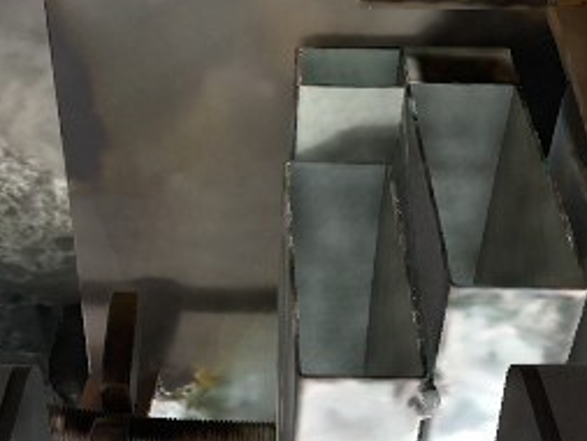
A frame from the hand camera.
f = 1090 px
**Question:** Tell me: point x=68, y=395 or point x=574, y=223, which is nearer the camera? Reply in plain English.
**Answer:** Looking at point x=68, y=395 and point x=574, y=223, the camera sits closer to point x=574, y=223.

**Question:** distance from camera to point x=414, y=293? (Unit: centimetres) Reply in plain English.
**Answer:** The camera sees point x=414, y=293 at a depth of 33.5cm.

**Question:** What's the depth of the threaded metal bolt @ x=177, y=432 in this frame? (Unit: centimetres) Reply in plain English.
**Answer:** From the look of it, the threaded metal bolt @ x=177, y=432 is 41.5cm from the camera.

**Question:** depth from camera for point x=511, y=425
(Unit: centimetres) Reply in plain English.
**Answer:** The range from the camera to point x=511, y=425 is 10.2cm.

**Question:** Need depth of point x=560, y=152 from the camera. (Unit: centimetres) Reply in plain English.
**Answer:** The photo places point x=560, y=152 at a depth of 32.3cm.

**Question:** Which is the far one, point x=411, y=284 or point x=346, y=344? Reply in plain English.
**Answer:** Between point x=411, y=284 and point x=346, y=344, the one lying at greater depth is point x=346, y=344.

